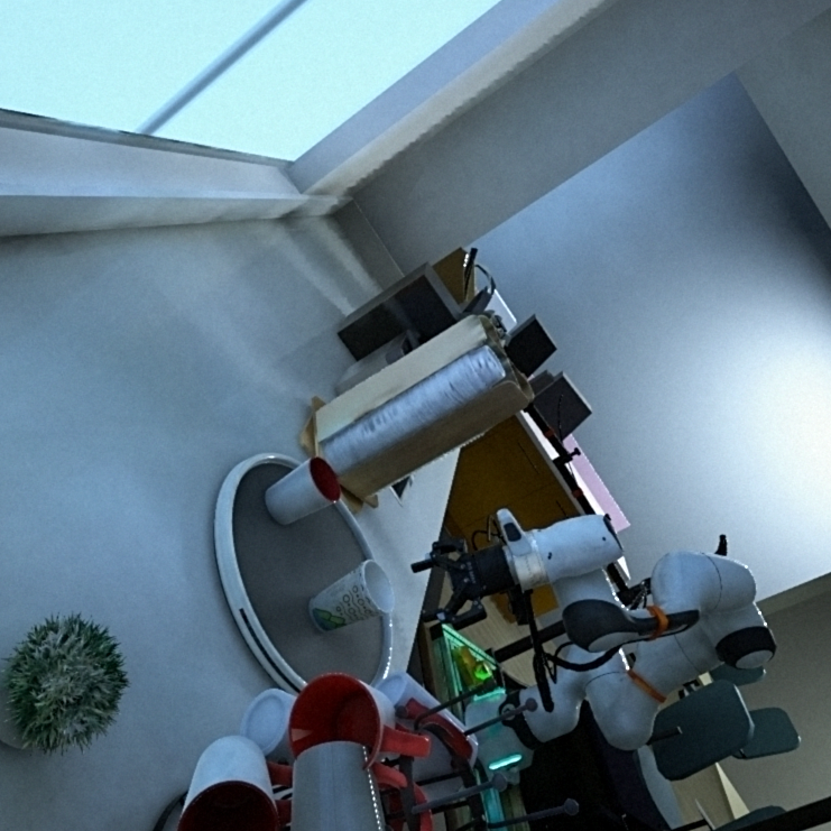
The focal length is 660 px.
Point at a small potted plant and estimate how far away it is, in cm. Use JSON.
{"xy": [67, 692], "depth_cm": 59.4}
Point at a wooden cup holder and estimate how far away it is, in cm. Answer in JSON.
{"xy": [361, 482], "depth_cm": 144.5}
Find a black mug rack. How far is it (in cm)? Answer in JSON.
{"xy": [498, 778], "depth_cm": 53.2}
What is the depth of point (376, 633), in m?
1.233
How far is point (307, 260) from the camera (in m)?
2.155
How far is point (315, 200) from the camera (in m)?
2.250
